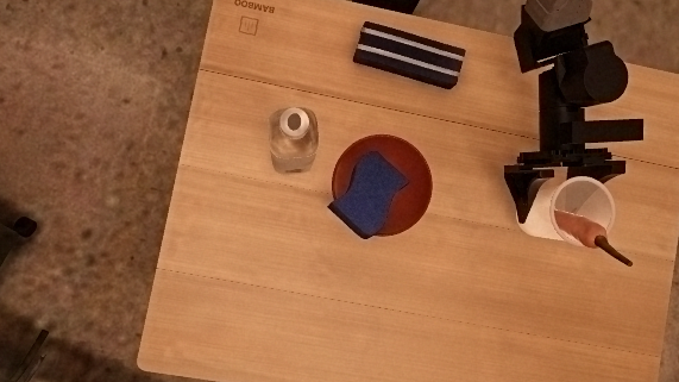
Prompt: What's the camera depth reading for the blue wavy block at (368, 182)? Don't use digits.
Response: seventy-three centimetres

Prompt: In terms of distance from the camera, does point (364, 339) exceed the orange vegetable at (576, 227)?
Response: yes

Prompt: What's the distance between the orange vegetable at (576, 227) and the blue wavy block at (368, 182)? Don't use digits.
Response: twenty-eight centimetres

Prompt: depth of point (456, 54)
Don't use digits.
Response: eighty centimetres

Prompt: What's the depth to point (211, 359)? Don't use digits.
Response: seventy-five centimetres

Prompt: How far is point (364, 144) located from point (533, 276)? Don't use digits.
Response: thirty-four centimetres

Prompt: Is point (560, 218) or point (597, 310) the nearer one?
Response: point (560, 218)

